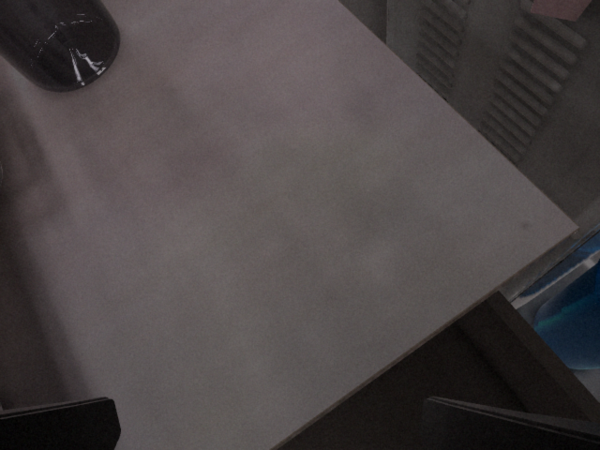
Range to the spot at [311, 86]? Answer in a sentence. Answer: Measured from the camera, the spot at [311, 86] is 260 mm away.
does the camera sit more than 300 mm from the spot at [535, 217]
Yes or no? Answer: no
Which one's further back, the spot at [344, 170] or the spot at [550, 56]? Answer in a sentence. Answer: Out of the spot at [344, 170] and the spot at [550, 56], the one further from the camera is the spot at [550, 56].
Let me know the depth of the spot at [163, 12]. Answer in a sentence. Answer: Looking through the camera, the spot at [163, 12] is about 306 mm away.
